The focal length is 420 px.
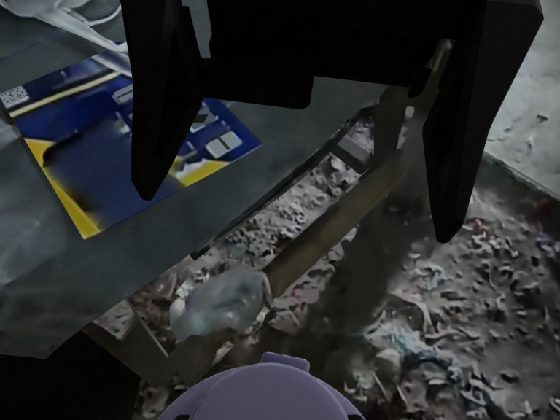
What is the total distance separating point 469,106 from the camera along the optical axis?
13.3 cm

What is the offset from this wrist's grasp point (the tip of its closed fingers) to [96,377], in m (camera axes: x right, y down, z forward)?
(-0.252, 0.179, 0.487)

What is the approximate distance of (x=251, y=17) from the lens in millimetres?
188

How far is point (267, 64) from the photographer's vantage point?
189mm

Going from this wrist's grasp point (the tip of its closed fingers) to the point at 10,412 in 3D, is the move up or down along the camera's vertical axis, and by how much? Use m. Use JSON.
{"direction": "down", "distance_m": 0.212}

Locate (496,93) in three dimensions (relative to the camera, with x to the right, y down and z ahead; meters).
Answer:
(0.068, -0.037, 0.133)

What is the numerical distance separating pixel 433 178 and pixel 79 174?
0.299 meters

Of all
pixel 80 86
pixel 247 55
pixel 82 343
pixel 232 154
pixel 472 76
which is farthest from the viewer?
pixel 82 343

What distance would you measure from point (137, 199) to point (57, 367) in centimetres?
38.5

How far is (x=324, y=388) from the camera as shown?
0.093m

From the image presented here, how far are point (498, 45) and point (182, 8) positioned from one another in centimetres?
11.2

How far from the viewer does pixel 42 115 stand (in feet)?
1.283

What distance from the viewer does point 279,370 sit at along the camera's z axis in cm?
9.4

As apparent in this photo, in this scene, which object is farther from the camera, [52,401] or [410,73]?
[52,401]

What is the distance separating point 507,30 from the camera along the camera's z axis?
135 mm

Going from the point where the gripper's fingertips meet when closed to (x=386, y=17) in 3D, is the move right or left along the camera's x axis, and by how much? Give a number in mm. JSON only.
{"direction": "right", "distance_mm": 41}

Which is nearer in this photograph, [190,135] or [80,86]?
[190,135]

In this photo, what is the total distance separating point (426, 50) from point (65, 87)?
1.171 ft

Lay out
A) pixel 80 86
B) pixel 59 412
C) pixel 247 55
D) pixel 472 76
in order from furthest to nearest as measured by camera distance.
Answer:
1. pixel 59 412
2. pixel 80 86
3. pixel 247 55
4. pixel 472 76

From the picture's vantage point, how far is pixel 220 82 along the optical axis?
0.196 meters

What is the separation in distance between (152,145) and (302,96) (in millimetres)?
82

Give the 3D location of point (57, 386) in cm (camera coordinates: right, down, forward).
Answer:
(-30.1, 23.9, 57.2)

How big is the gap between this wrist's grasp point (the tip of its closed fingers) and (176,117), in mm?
124

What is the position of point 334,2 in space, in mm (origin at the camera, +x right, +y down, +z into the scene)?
(19, -74, 151)

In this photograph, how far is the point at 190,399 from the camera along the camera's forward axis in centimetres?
11.0

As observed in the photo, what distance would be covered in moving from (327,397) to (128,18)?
13.2 centimetres

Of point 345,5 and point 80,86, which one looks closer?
point 345,5
